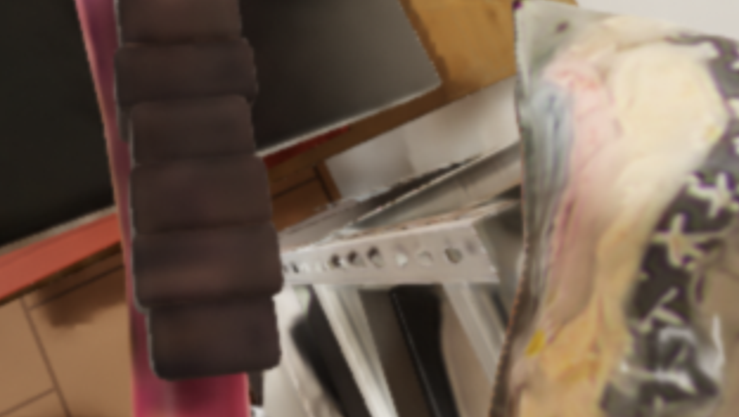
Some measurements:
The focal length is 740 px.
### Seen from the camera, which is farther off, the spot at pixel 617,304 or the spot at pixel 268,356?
It would be the spot at pixel 617,304.

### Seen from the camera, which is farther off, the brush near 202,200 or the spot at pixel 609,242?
It would be the spot at pixel 609,242.

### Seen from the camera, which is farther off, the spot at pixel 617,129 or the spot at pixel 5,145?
It would be the spot at pixel 617,129.

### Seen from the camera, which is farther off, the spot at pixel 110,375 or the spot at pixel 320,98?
It would be the spot at pixel 110,375.

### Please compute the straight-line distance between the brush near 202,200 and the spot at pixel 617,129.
Roughly 285 millimeters.

